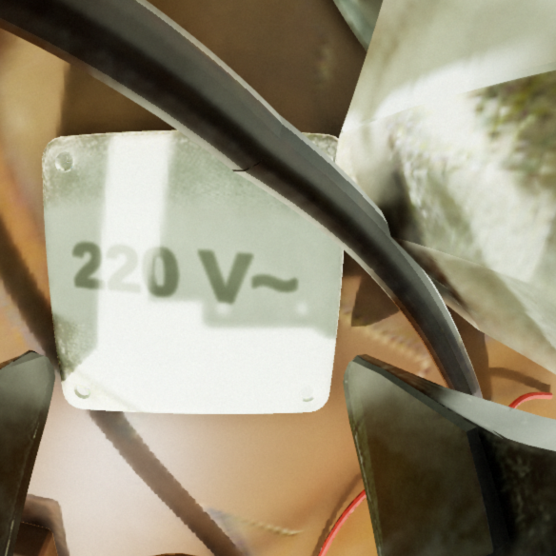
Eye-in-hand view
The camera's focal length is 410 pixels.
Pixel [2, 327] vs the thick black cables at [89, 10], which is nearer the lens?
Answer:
The thick black cables at [89, 10], I think.
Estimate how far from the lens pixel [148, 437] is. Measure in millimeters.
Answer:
That's 130 mm.
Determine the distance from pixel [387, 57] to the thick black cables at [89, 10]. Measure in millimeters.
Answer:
Just about 60 mm.
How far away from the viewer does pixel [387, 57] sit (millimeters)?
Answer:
Estimated at 70 mm.
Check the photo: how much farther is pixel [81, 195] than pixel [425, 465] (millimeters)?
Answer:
Close to 27 mm.
